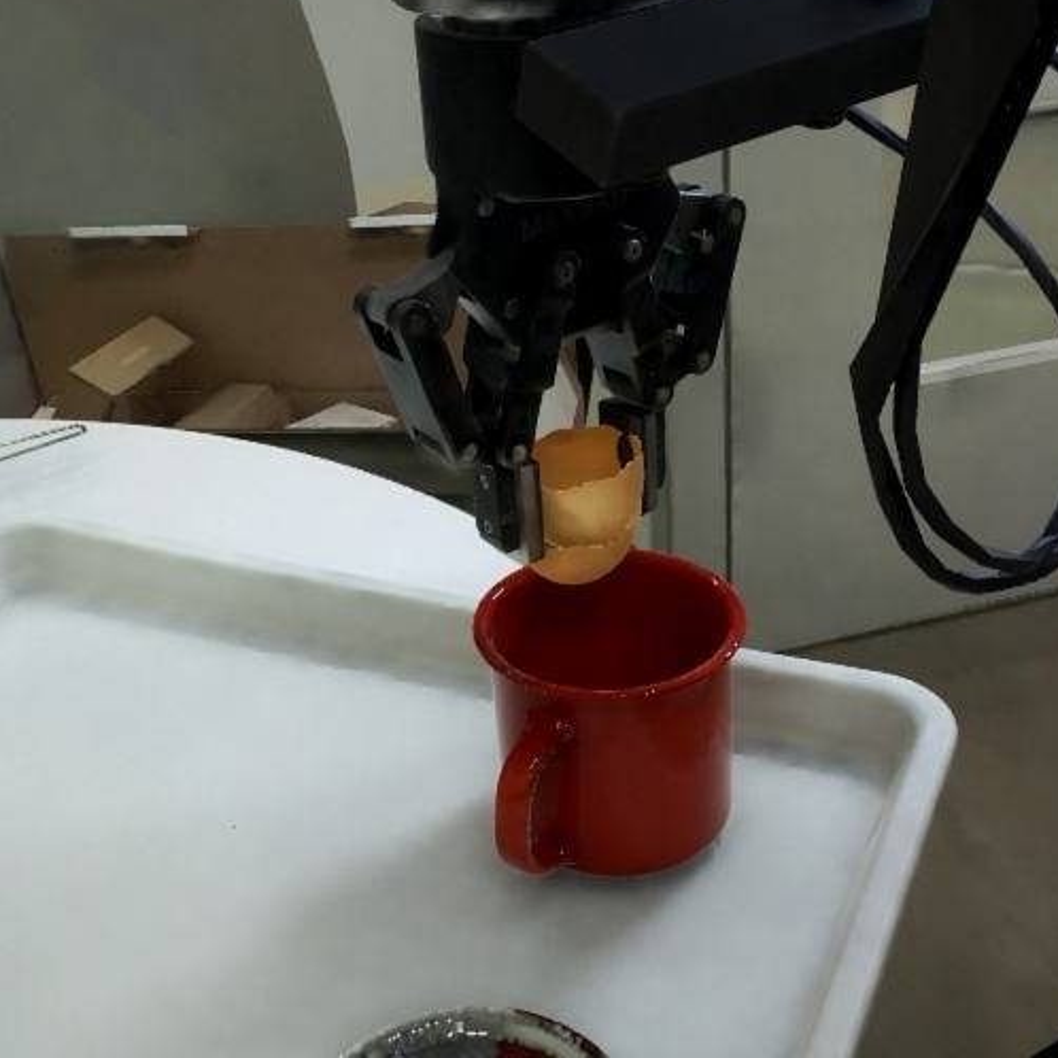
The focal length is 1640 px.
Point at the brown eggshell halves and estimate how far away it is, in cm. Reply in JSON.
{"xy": [555, 566], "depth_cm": 53.1}
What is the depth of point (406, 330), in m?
0.464
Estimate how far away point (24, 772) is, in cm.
64.7
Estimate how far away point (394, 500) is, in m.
0.828
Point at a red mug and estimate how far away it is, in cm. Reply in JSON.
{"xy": [615, 753], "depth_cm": 52.9}
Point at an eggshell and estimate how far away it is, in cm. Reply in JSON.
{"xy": [581, 468], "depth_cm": 55.5}
